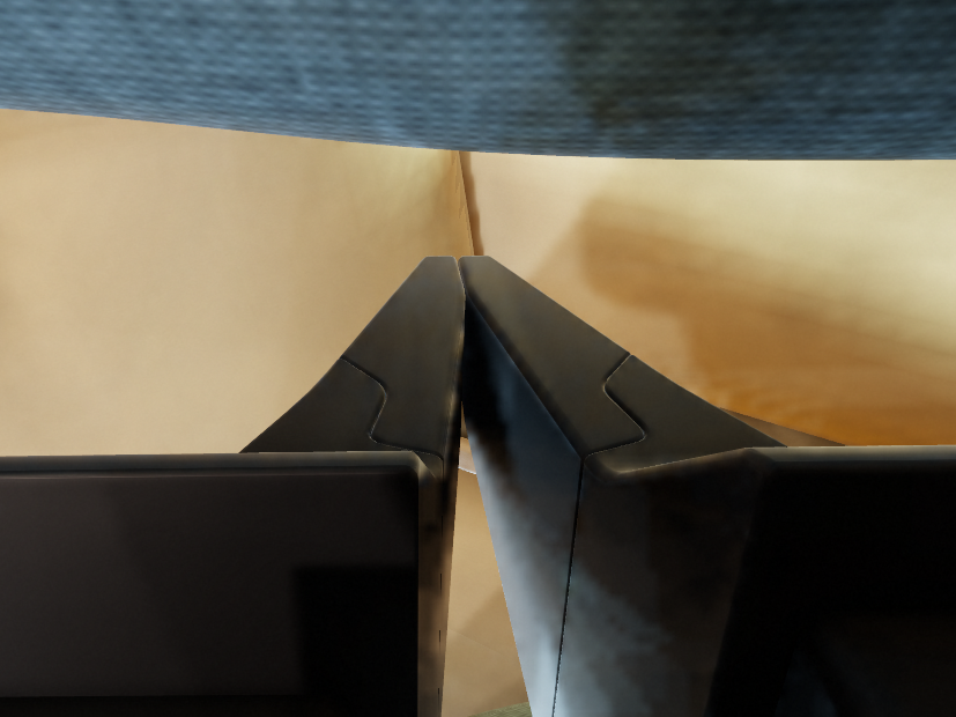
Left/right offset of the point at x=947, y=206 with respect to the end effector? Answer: Probably 0.151 meters to the right.
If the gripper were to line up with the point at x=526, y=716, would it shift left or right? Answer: right
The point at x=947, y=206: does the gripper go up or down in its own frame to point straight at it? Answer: It's down.
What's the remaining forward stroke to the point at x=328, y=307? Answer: 0.162 meters forward.
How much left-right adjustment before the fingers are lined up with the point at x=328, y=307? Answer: Just about 0.027 meters to the left.
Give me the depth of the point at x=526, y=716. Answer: Estimated at 0.178 meters.
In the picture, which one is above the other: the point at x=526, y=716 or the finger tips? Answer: In the picture, the finger tips are above the point at x=526, y=716.
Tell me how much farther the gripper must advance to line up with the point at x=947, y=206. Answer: Roughly 0.127 meters.
